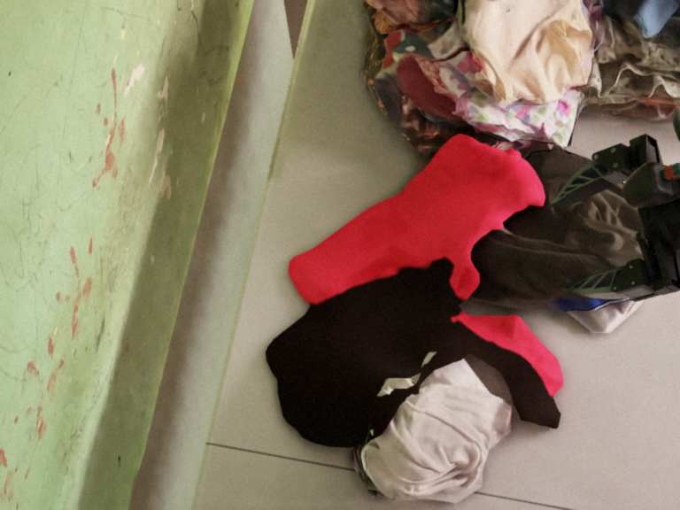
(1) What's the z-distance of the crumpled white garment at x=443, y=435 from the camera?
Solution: Around 4.2 feet.
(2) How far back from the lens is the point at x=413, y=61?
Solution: Depth: 4.6 feet.
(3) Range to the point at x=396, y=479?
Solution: 4.3 feet from the camera.
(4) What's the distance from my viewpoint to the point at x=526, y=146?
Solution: Around 4.7 feet.
